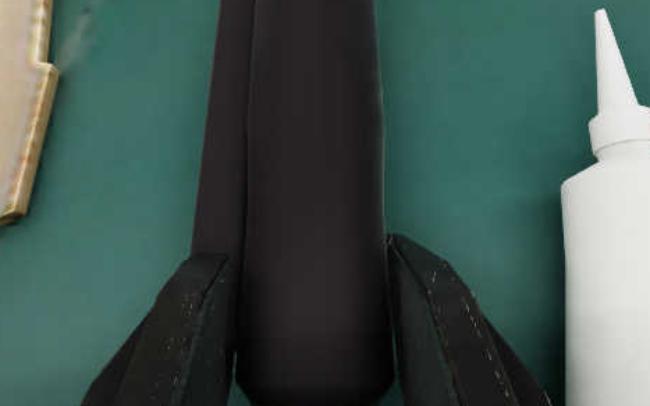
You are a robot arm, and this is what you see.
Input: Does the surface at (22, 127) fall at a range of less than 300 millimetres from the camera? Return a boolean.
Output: true
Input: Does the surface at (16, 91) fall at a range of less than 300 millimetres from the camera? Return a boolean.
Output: true
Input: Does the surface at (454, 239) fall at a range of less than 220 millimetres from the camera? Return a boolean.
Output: true
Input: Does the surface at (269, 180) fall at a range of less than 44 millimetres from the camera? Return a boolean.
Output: false
